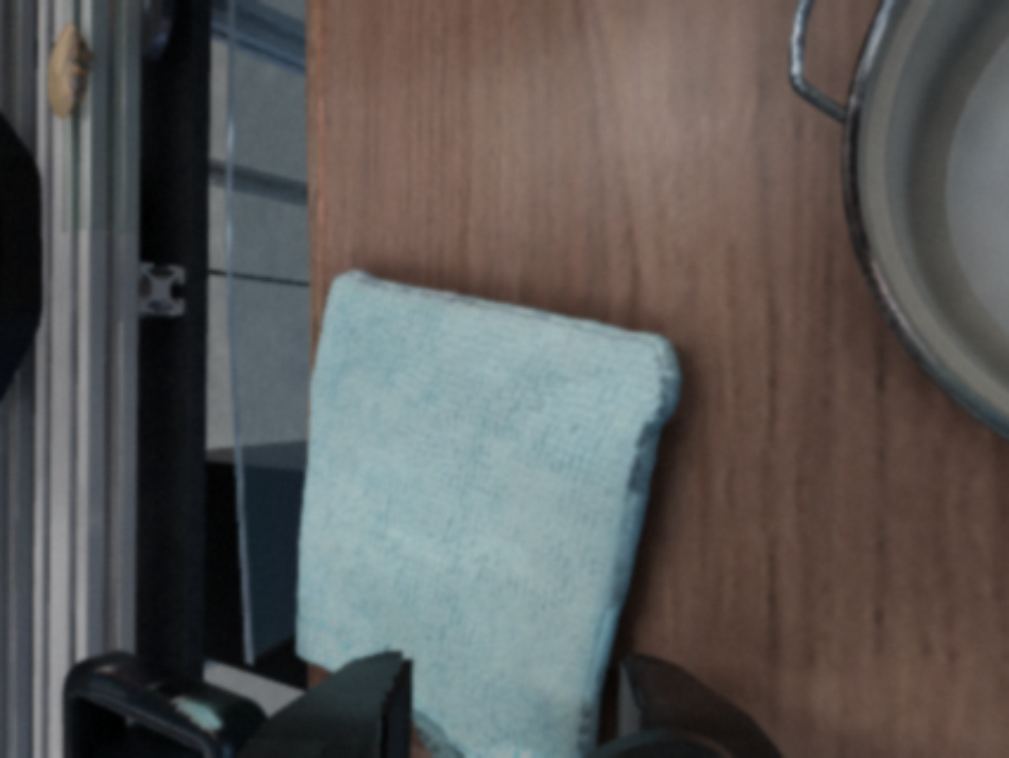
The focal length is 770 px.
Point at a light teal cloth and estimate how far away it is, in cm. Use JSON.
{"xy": [436, 491], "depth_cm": 18.8}
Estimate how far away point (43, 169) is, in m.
0.30
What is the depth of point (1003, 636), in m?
0.13
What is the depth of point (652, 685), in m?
0.13
